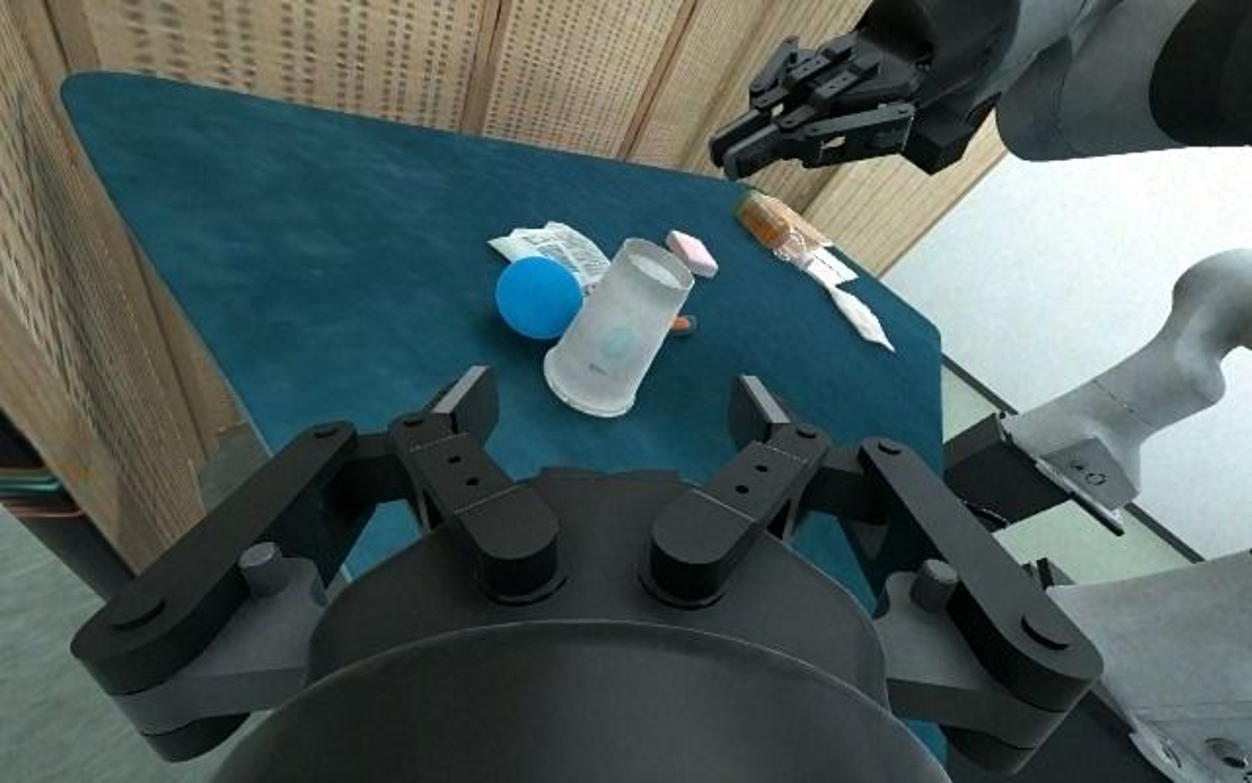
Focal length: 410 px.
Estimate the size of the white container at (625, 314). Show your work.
Actual span ≈ 12.4 cm
Edge pixels: (575, 408), (657, 245)
Span in pixels = sqrt((657 - 575)^2 + (408 - 245)^2) = 182 px
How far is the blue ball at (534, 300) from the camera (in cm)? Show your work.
Actual span ≈ 5.7 cm
Edge pixels: (516, 330), (559, 262)
Span in pixels = sqrt((559 - 516)^2 + (330 - 262)^2) = 80 px
Depth = focal length * actual span / span in pixels = 410 * 5.7 / 80 = 29.2 cm
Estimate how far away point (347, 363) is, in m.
0.23
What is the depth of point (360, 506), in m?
0.10
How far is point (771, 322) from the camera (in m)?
0.58
